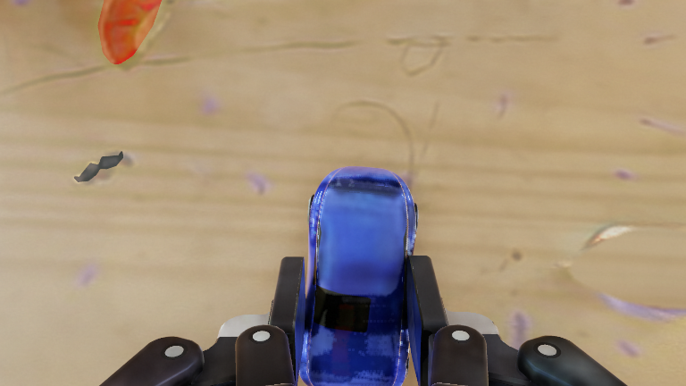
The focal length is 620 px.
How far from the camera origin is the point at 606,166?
246 millimetres

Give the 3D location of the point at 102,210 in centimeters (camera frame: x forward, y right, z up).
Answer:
(24.8, -9.7, -0.7)

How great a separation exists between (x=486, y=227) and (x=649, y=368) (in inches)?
3.18

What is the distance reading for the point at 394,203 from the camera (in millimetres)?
181

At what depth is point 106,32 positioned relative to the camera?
25.8 cm

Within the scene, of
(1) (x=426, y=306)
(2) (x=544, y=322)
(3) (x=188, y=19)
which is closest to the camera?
(1) (x=426, y=306)

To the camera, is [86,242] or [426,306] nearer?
[426,306]

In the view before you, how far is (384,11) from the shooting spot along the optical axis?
10.13 inches

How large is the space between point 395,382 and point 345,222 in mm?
50

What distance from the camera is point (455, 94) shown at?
0.25 metres

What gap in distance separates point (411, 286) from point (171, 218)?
115mm

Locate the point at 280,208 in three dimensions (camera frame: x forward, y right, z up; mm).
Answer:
(246, -25, -6)

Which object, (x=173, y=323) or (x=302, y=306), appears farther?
(x=173, y=323)

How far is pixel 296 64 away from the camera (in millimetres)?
255

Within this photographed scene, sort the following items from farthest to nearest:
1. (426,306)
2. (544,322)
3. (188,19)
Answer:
1. (188,19)
2. (544,322)
3. (426,306)

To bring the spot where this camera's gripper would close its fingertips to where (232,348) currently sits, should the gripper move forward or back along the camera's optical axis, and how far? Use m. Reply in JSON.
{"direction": "back", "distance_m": 0.043}

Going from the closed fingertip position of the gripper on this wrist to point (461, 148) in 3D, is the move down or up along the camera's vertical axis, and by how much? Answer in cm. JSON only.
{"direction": "up", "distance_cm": 4.6}

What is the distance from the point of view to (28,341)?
241 mm

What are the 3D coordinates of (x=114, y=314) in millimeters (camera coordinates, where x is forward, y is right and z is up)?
(242, -89, -47)

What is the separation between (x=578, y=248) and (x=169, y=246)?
0.529ft

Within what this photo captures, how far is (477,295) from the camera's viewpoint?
0.786 ft

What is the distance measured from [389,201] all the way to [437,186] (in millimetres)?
70

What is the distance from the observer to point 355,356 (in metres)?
0.18

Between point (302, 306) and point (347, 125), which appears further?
point (347, 125)

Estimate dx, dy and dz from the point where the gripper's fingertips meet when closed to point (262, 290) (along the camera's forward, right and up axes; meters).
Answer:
(0.053, -0.036, -0.011)

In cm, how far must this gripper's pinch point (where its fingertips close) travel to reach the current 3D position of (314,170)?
7.2

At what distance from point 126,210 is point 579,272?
181mm
